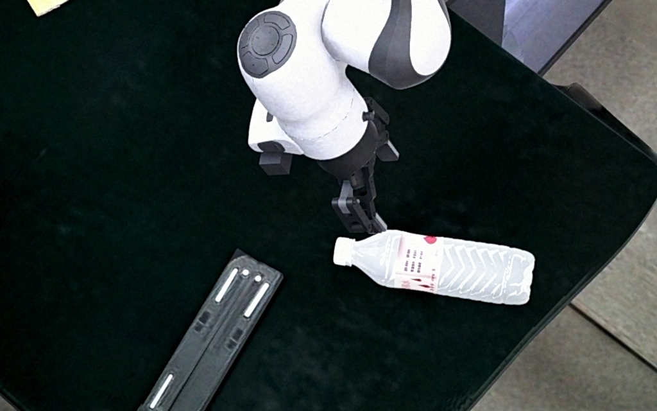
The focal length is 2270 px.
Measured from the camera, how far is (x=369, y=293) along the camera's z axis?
2.65 meters

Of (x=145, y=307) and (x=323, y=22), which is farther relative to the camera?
(x=145, y=307)

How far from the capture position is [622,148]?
2713 mm

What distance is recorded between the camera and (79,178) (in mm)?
2716

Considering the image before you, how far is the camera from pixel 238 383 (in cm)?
260.5

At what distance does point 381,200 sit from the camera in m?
2.69

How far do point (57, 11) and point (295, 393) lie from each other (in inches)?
22.93

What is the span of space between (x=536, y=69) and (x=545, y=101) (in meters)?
0.63

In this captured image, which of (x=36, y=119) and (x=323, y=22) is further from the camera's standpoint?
(x=36, y=119)

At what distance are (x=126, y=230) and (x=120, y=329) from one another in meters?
0.12

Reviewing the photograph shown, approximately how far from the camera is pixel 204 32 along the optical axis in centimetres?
279.2

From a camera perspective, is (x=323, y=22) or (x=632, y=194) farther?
(x=632, y=194)

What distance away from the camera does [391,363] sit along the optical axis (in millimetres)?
2610

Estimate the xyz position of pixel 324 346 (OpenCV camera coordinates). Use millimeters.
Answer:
(-4, 162, 2621)

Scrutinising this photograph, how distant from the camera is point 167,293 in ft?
8.70

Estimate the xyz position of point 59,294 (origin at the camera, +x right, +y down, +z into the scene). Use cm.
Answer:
(-31.4, 10.4, 265.6)

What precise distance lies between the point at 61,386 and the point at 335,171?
0.42 m
